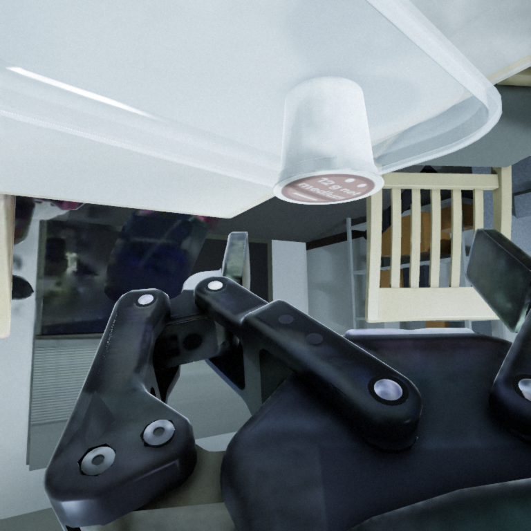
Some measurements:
### Robot self-check: advance 80 mm in gripper direction; still short of the surface at (146,157)?
[1] No [2] Yes
[2]

### What's the sideways correction so the jaws line up with the white cup @ (326,160)?
left 12 mm

### Quick one: fingertip distance to the surface at (136,206)?
[1] 148 mm [2] 81 mm [3] 269 mm
[3]

